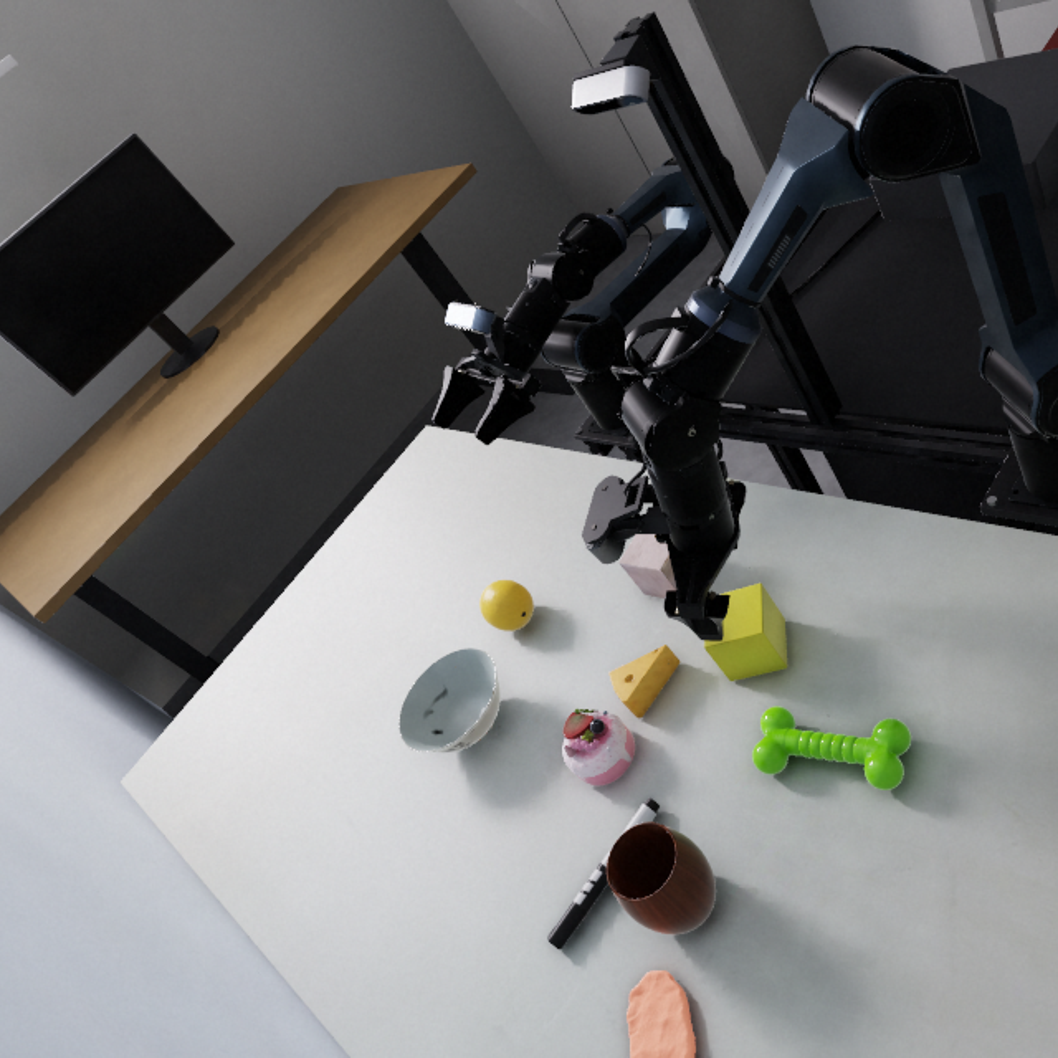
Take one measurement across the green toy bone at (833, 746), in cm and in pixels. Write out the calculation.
Actual span ≈ 11.6 cm
Endpoints: (763, 737), (899, 755)
Apparent span = √((899 − 763)² + (755 − 737)²) = 137 px
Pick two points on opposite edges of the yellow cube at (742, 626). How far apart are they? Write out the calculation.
Actual span ≈ 8.4 cm
Endpoints: (734, 590), (754, 676)
Apparent span = √((754 − 734)² + (676 − 590)²) = 88 px
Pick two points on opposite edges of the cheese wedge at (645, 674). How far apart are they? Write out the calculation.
Actual span ≈ 7.2 cm
Endpoints: (620, 700), (671, 649)
Apparent span = √((671 − 620)² + (700 − 649)²) = 72 px
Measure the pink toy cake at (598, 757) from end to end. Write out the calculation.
Actual span ≈ 7.0 cm
Endpoints: (598, 710), (598, 785)
Apparent span = 785 − 710 = 75 px
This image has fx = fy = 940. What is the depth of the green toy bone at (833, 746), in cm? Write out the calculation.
Distance = focal length × actual span / apparent span = 940 × 11.6 / 137 = 79.6 cm
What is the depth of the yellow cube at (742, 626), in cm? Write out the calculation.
Distance = focal length × actual span / apparent span = 940 × 8.4 / 88 = 89.7 cm
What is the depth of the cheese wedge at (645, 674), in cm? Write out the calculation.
Distance = focal length × actual span / apparent span = 940 × 7.2 / 72 = 94.0 cm
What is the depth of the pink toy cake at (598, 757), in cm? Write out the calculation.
Distance = focal length × actual span / apparent span = 940 × 7.0 / 75 = 87.7 cm
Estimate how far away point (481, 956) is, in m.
0.844
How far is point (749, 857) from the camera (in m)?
0.777
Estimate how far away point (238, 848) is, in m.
1.105
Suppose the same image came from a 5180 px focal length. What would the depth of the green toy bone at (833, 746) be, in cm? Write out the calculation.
Distance = focal length × actual span / apparent span = 5180 × 11.6 / 137 = 438.6 cm
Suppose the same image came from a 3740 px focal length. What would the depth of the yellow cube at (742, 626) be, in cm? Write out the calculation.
Distance = focal length × actual span / apparent span = 3740 × 8.4 / 88 = 357.0 cm
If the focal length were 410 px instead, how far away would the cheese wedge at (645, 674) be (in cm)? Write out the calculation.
Distance = focal length × actual span / apparent span = 410 × 7.2 / 72 = 41.0 cm
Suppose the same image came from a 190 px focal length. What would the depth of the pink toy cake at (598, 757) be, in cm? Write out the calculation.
Distance = focal length × actual span / apparent span = 190 × 7.0 / 75 = 17.7 cm
